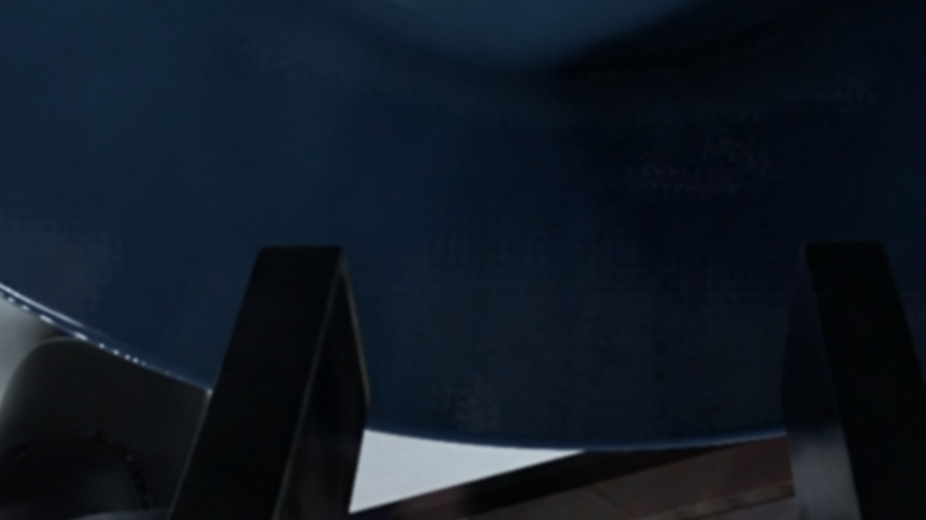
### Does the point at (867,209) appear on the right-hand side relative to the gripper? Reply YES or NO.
YES

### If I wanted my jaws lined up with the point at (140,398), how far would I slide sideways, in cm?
Roughly 10.8 centimetres to the left for the point at (140,398).

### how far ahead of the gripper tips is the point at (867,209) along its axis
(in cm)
6.6 centimetres from the fingertips.

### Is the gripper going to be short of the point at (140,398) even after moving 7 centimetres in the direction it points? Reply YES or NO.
YES

